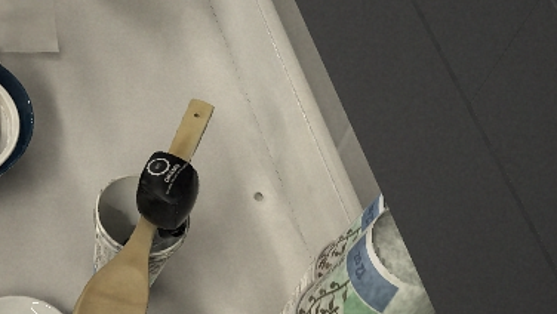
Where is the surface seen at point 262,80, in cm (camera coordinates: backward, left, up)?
(-128.3, 1.7, 8.6)

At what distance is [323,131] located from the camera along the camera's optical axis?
1.194 meters

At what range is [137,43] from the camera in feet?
4.364

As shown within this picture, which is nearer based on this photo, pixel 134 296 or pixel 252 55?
pixel 134 296

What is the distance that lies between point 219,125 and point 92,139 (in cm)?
15.0

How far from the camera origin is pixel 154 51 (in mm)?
1331

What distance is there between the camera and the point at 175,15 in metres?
1.373

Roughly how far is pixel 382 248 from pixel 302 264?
0.503 metres

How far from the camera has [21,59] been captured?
126.9cm

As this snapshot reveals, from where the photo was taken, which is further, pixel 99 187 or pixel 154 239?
pixel 99 187

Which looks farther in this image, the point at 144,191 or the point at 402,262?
the point at 144,191

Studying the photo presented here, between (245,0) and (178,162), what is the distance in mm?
339

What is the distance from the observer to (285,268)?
3.956 feet

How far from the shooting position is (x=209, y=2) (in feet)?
4.599

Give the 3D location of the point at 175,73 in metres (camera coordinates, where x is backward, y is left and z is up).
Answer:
(-1.320, 0.119, 0.097)

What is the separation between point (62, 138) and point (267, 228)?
0.792ft

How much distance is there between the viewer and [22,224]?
1.148 metres
